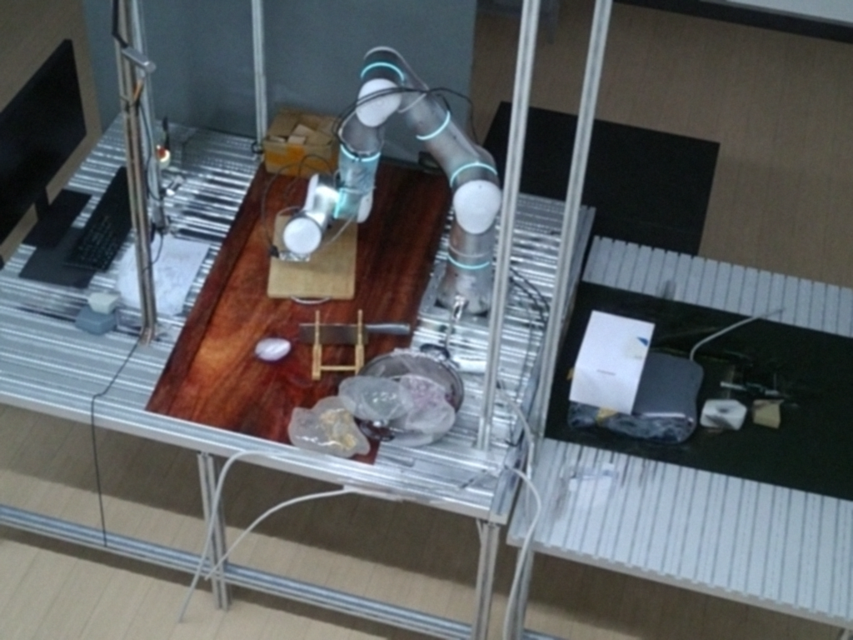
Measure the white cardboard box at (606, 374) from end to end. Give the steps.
True span: about 25.1 cm
Edges: (598, 406), (622, 317)
Span in pixels = sqrt((622 - 598)^2 + (406 - 317)^2) = 92 px
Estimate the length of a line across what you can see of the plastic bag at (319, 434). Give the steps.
True span: about 16.1 cm
Edges: (292, 443), (354, 423)
Span in pixels = sqrt((354 - 292)^2 + (443 - 423)^2) = 65 px
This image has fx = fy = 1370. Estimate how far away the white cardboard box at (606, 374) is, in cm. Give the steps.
Distance = focal length * true span / span in pixels = 1370 * 25.1 / 92 = 373.8 cm
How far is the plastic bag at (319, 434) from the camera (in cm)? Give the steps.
Distance = focal length * true span / span in pixels = 1370 * 16.1 / 65 = 339.3 cm
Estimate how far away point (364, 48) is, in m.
3.980
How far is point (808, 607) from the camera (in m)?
3.212
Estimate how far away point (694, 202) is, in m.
4.234
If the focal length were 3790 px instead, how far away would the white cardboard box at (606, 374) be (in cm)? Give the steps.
Distance = focal length * true span / span in pixels = 3790 * 25.1 / 92 = 1034.0 cm
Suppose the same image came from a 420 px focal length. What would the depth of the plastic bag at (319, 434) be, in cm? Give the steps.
Distance = focal length * true span / span in pixels = 420 * 16.1 / 65 = 104.0 cm
